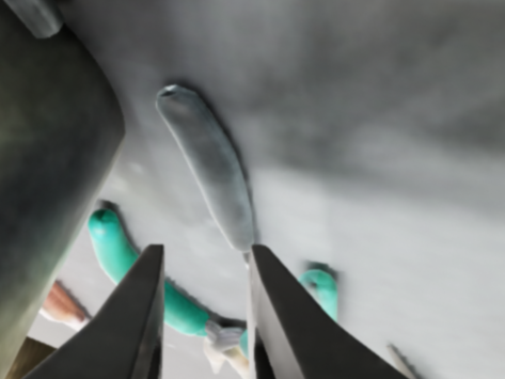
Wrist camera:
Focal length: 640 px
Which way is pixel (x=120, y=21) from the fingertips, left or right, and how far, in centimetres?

1.5 centimetres to the left

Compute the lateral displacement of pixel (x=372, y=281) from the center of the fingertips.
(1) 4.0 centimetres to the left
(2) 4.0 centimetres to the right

(2)

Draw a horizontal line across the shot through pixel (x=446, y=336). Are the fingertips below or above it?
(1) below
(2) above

(2)

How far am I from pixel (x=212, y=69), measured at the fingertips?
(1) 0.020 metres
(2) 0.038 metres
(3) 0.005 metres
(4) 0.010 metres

(2)

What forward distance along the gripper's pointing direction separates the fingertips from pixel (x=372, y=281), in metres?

0.022 metres

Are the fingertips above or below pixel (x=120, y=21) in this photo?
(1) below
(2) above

(1)

